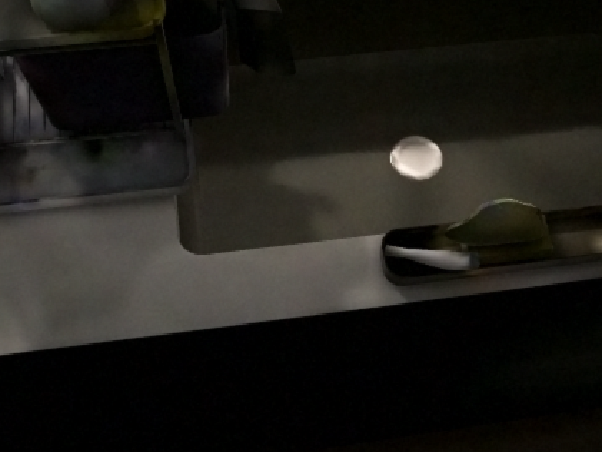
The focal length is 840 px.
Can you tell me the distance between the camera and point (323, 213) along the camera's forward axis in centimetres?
133.7

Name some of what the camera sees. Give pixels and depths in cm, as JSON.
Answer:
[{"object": "white utensil", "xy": [436, 259], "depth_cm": 99.2}]

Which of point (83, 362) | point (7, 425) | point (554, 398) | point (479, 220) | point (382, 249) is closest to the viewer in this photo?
point (479, 220)

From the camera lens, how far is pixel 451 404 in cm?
161.4

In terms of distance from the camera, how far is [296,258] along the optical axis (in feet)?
3.364

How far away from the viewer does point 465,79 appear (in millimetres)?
1455

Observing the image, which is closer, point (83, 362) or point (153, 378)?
point (83, 362)

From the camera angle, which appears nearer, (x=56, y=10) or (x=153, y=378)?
(x=56, y=10)

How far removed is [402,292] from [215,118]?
0.550 meters

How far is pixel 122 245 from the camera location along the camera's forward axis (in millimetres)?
1030

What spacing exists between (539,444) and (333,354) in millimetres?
846

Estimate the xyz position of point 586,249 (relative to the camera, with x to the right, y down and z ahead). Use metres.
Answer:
(0.358, 0.029, 1.030)

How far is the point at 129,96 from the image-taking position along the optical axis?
3.279 feet

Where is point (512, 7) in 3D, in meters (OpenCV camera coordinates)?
(0.355, -0.366, 1.392)

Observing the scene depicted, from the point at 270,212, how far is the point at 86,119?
1.268 feet

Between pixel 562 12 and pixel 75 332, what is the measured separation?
96.8 cm

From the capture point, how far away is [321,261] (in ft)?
3.360

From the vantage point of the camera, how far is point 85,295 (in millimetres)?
1001
